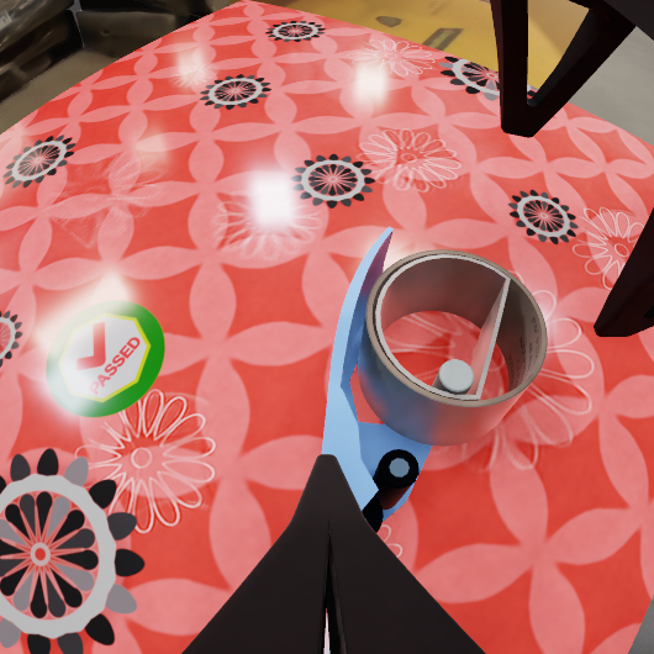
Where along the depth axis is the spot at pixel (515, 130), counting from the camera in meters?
Around 0.162 m
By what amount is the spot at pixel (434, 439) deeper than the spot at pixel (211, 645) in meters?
Around 0.151 m
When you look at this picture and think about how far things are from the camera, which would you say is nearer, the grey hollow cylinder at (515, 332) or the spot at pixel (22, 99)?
The grey hollow cylinder at (515, 332)
